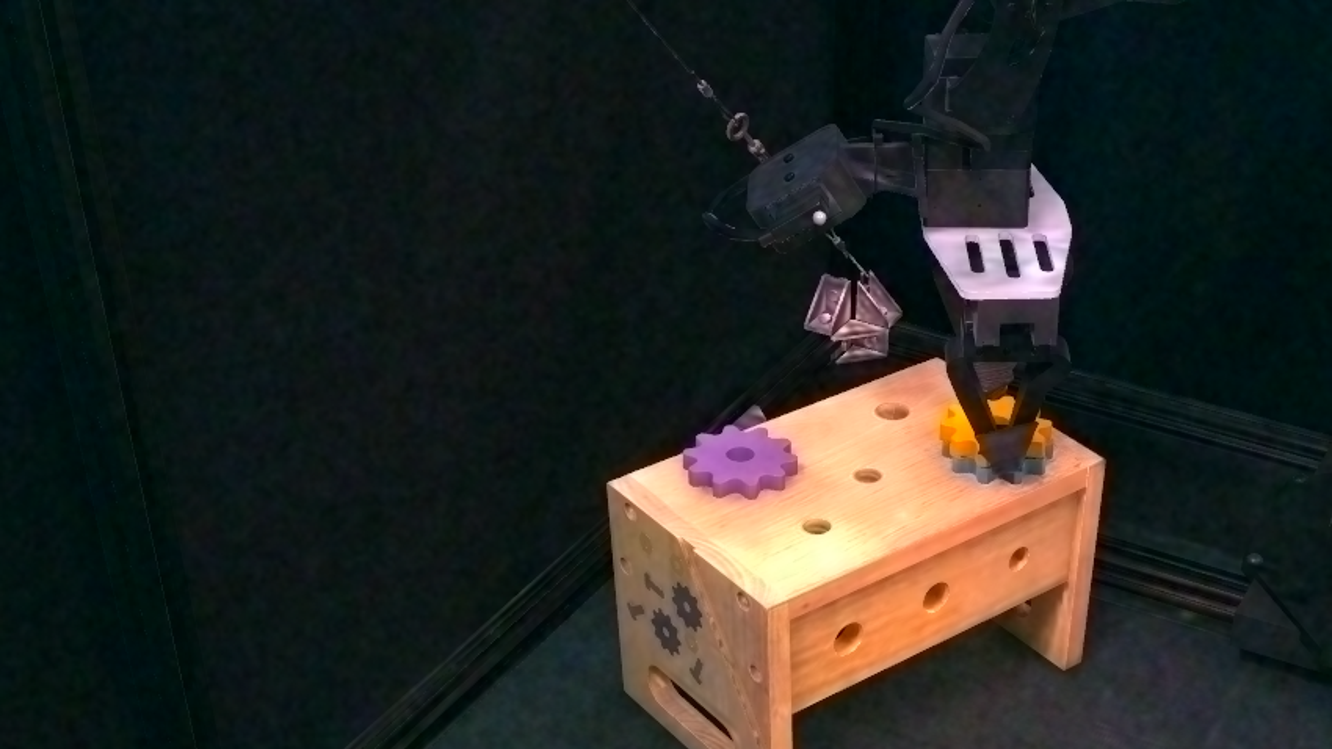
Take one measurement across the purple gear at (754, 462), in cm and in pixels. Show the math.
Physical span ≈ 5.4 cm
Opposite edges: (683, 459), (797, 465)
Apparent span = √((797 − 683)² + (465 − 459)²) = 114 px
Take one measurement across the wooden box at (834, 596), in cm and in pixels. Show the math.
Physical span ≈ 25.3 cm
Opposite edges: (623, 677), (1101, 496)
Apparent span = √((1101 − 623)² + (677 − 496)²) = 511 px
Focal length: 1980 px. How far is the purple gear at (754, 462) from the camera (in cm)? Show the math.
Distance from the camera = focal length × physical span / apparent span = 1980 × 5.4 / 114 = 93.8 cm
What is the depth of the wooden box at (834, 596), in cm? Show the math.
Distance from the camera = focal length × physical span / apparent span = 1980 × 25.3 / 511 = 98.0 cm
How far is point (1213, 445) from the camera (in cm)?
122.5
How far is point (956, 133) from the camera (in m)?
0.836
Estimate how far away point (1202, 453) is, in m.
1.222
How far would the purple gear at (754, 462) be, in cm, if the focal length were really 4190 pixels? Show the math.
Distance from the camera = focal length × physical span / apparent span = 4190 × 5.4 / 114 = 198.5 cm
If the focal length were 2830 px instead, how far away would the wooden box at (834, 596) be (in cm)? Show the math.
Distance from the camera = focal length × physical span / apparent span = 2830 × 25.3 / 511 = 140.1 cm
